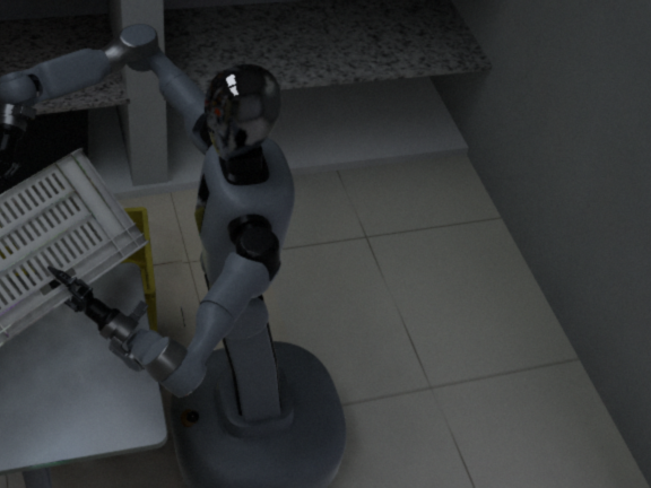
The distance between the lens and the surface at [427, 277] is 3.90m.
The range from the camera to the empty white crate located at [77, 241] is 2.35m.
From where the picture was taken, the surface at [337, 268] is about 3.88m away.
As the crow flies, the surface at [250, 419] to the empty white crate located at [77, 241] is 0.91m.
